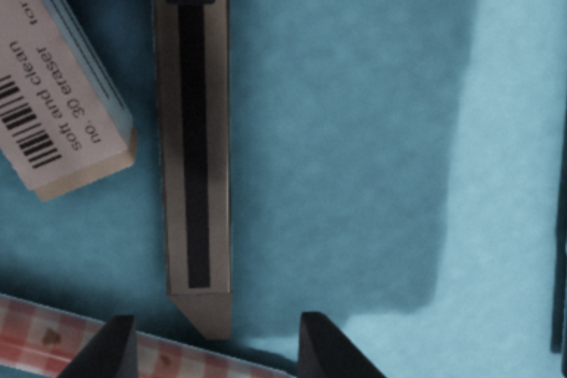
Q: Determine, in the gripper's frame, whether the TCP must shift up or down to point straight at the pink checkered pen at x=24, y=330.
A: In gripper coordinates, pointing straight at the pink checkered pen at x=24, y=330 requires the gripper to move down.
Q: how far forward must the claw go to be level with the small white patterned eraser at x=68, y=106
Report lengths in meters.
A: Along the gripper's pointing direction, the small white patterned eraser at x=68, y=106 lies ahead of the fingertips by 0.018 meters.
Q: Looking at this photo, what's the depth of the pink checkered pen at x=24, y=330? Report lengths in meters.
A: Measured from the camera, the pink checkered pen at x=24, y=330 is 0.133 meters away.
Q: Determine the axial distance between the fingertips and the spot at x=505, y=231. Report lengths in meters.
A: Measured along the approach axis, the fingertips are short of the spot at x=505, y=231 by 0.029 meters.
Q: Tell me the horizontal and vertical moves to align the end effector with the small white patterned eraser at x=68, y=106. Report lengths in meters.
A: In the wrist camera view, aligning the jaws with the small white patterned eraser at x=68, y=106 takes a move of 0.020 meters to the left and 0.029 meters up.
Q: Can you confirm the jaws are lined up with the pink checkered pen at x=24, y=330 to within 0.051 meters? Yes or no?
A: yes
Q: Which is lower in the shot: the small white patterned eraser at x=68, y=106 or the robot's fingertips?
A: In the shot, the robot's fingertips appear lower than the small white patterned eraser at x=68, y=106.
